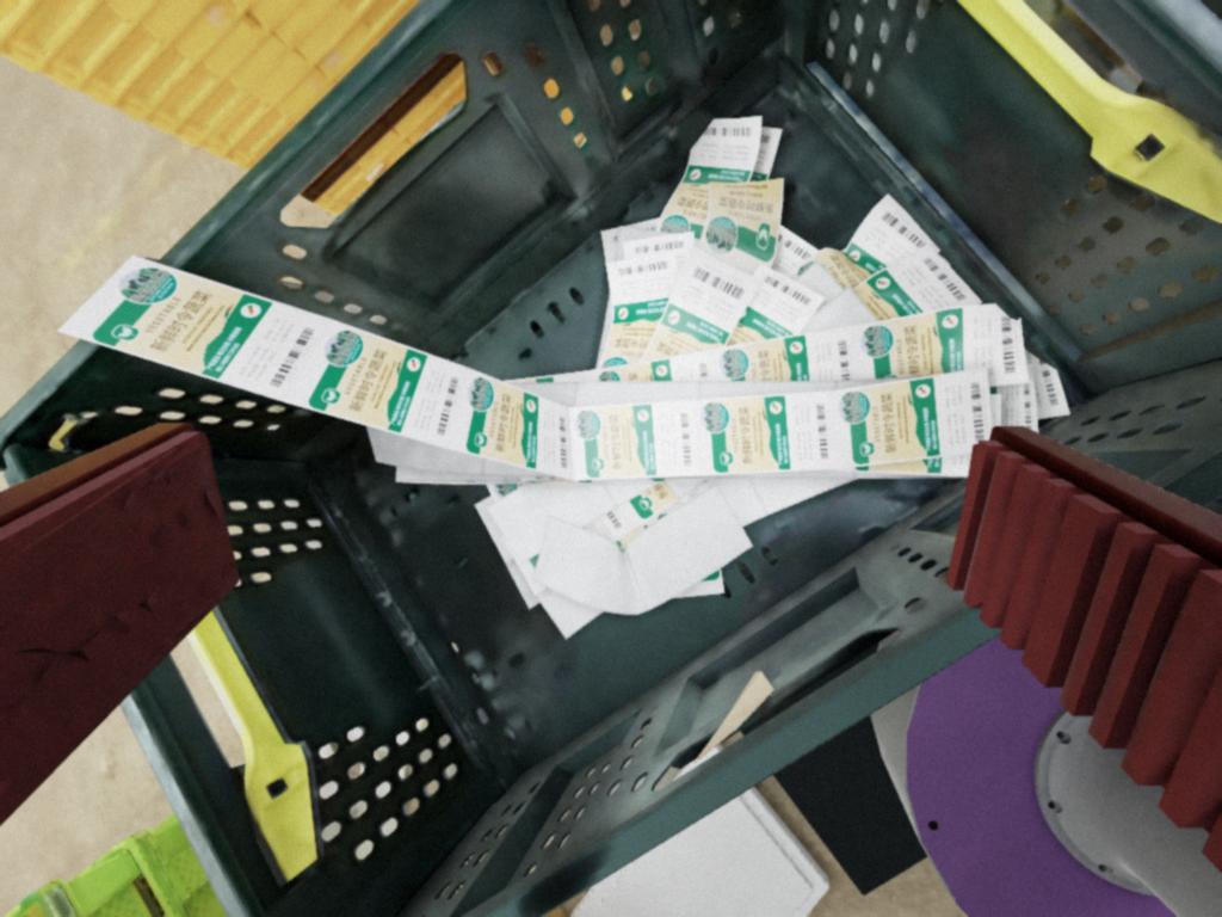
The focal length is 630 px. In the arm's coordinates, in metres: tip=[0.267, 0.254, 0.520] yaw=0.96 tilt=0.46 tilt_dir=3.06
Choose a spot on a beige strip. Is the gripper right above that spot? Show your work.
Beige strip: pixel (745, 702)
Going straight down, the gripper lands at: (729, 477)
Error right in the image ≈ 0.015 m
Error up in the image ≈ -0.110 m
Image right, in the arm's axes = (cos(yaw), sin(yaw)) = (cos(0.96), sin(0.96)) = (0.574, 0.819)
Image up, in the arm's axes = (-sin(yaw), cos(yaw)) = (-0.819, 0.574)
Move = error right × image right + error up × image up = 0.015 × (0.574, 0.819) + (-0.110) × (-0.819, 0.574) = (0.099, -0.051) m
Goal = tip + move = (0.267, 0.254) + (0.099, -0.051) = (0.366, 0.203) m
Distance to move = √(0.099² + (-0.051)²) = 0.111 m
Lined up (within 0.02 m)? 0.111 ≥ 0.02, so no
